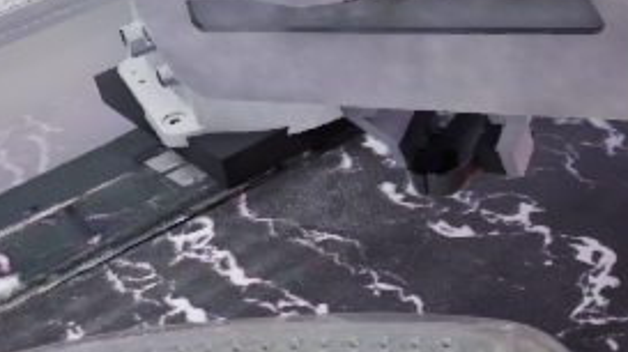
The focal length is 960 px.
### i need the depth for the spot at x=150, y=79
Options: 697 mm | 1172 mm | 414 mm | 246 mm
697 mm

### i need the depth for the spot at x=254, y=295
Options: 706 mm | 492 mm
492 mm

### i need the depth for the spot at x=281, y=136
Options: 596 mm | 425 mm | 303 mm
596 mm

### i need the depth for the spot at x=148, y=125
Options: 403 mm | 243 mm | 1113 mm | 670 mm
670 mm

